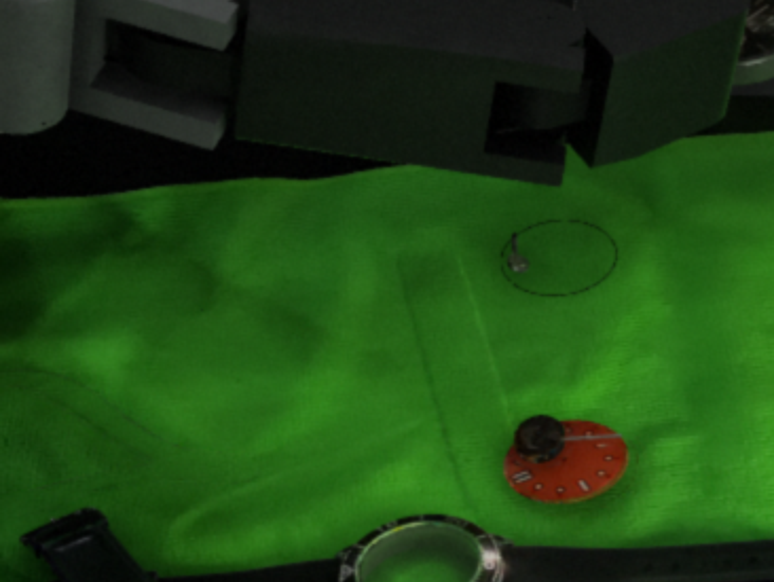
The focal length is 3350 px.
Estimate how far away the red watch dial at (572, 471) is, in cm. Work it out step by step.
Physical size: about 3.3 cm
Endpoints: (505, 477), (625, 467)
Size in the image = sqrt((625 - 505)^2 + (477 - 467)^2) = 120 px
Depth = focal length * physical size / size in the image = 3350 * 3.3 / 120 = 92.1 cm
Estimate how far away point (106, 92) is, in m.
0.89
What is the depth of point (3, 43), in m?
0.86
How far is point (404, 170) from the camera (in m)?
1.03
